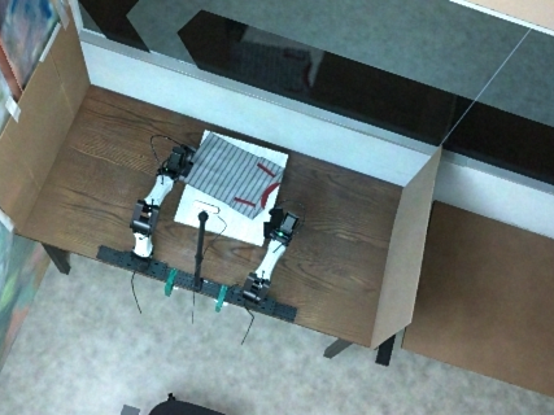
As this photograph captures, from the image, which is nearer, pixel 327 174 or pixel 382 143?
pixel 382 143

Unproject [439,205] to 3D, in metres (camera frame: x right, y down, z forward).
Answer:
(0.789, -0.009, 3.244)

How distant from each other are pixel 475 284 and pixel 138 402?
1.80 metres

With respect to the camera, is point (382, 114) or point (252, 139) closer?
point (382, 114)

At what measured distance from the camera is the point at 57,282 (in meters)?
3.62

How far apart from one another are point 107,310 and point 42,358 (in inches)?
15.64

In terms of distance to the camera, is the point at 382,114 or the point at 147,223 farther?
the point at 382,114

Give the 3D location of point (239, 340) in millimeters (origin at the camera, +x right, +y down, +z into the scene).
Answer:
(-204, 720, 3633)

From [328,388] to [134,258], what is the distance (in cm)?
138.5

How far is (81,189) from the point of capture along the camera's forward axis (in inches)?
119.81

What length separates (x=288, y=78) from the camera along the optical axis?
2.76 metres

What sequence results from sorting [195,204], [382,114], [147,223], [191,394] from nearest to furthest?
[195,204]
[147,223]
[382,114]
[191,394]

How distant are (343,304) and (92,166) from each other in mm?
1304

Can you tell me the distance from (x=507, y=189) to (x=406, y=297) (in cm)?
80.3

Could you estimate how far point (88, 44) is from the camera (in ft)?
9.56

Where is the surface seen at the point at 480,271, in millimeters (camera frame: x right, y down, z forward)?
(963, 304, 3150)

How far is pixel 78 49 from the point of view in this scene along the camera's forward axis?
9.596 ft

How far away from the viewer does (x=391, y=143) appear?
2919mm

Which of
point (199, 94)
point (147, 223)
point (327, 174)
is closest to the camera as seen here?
point (147, 223)

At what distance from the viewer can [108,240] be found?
2.98 metres

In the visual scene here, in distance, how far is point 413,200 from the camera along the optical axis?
293.8 cm

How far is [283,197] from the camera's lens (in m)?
3.15

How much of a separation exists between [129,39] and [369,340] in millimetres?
1667
